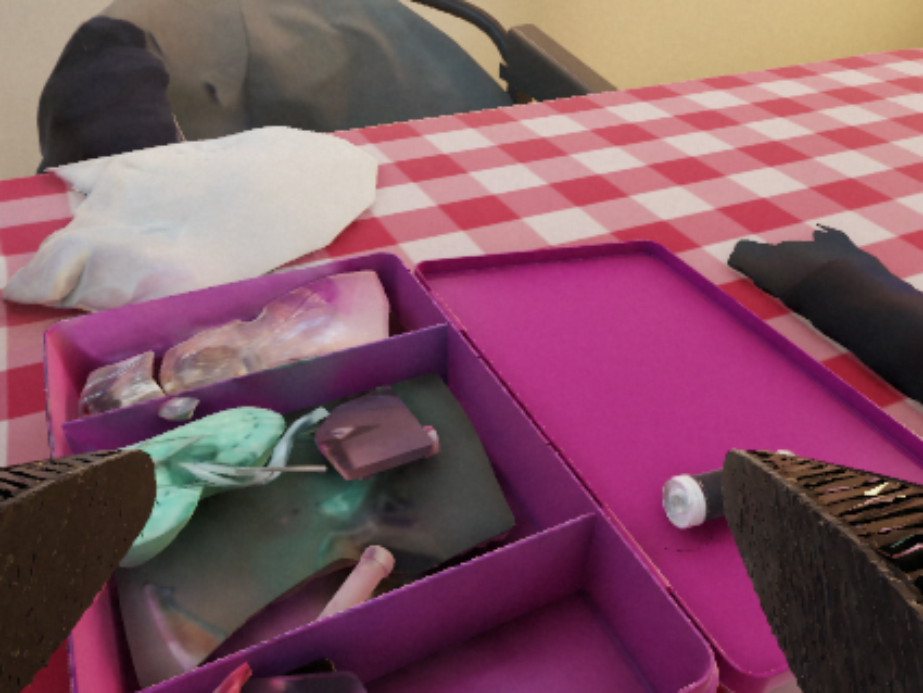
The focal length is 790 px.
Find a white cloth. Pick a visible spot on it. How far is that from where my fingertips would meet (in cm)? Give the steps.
Where the fingertips would meet: pixel (449, 432), depth ≈ 14.8 cm
White cloth: pixel (276, 179), depth ≈ 53.8 cm
Forward = object depth - fingertip depth = 53.8 - 14.8 = 39.0 cm
Right of the fingertips ≈ -15.4 cm
Down from the fingertips ≈ -13.2 cm
Distance = √(forward² + right² + down²) = √(39.0² + (-15.4)² + (-13.2)²) = 44.0 cm
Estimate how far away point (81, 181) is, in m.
0.57
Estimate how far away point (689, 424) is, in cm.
36.7
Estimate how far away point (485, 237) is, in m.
0.54
